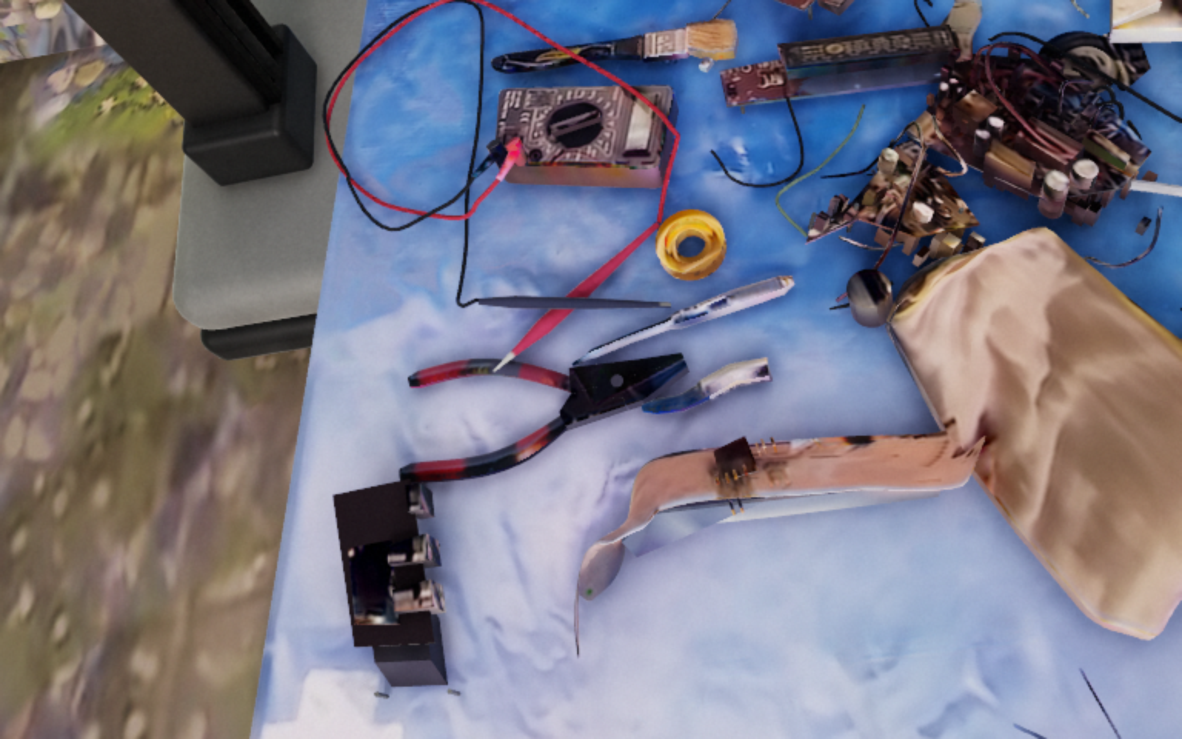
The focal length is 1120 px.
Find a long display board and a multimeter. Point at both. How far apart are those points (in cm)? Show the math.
Long display board: at (807, 65), depth: about 71.8 cm
Multimeter: at (625, 127), depth: about 72.9 cm
Gap across the image: about 12.1 cm
Depth gap = 72.9 - 71.8 = 1.1 cm
Total distance = sqrt(gap across the image^2 + depth gap^2) = sqrt(12.1^2 + 1.1^2) = 12.1 cm
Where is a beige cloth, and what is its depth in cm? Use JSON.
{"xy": [1044, 373], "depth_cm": 59.5}
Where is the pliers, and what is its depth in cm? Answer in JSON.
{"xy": [634, 388], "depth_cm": 67.9}
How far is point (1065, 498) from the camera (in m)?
0.577
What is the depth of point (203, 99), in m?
1.249
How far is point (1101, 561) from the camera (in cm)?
56.6
